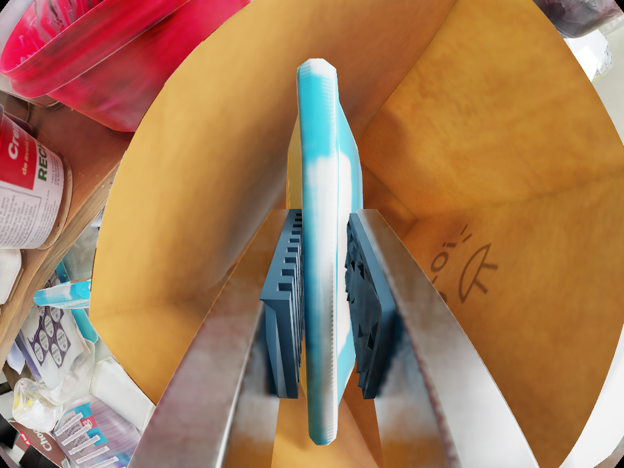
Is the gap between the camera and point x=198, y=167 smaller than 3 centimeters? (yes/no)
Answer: no
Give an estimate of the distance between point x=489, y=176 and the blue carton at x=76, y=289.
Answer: 34.5 centimeters
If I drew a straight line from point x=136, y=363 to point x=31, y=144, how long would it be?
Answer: 24.7 centimeters
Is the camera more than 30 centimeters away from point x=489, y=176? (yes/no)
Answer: no
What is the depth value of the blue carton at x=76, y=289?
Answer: 17.1 centimeters
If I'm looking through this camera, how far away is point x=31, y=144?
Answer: 12.5 centimeters
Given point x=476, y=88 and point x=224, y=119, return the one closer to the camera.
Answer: point x=224, y=119
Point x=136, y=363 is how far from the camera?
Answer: 3.9 centimeters
